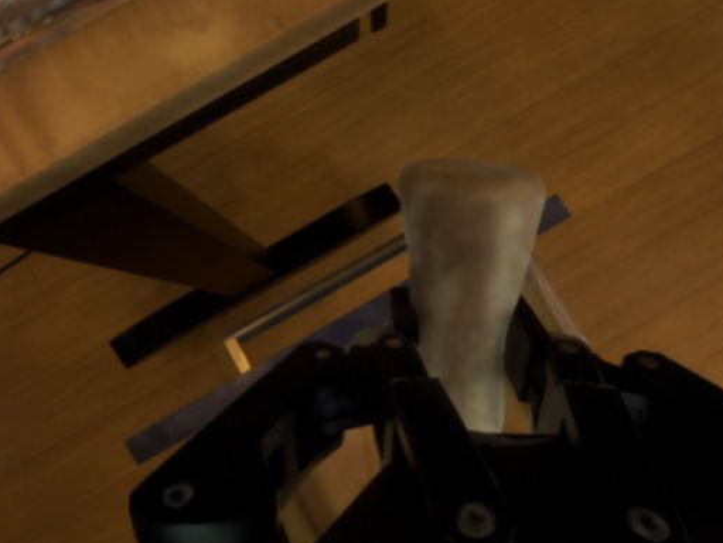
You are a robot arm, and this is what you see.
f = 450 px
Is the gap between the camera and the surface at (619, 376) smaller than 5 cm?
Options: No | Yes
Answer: No
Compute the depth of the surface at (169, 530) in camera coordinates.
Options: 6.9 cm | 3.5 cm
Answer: 6.9 cm
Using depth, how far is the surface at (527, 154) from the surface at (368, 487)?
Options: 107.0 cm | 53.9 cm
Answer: 107.0 cm
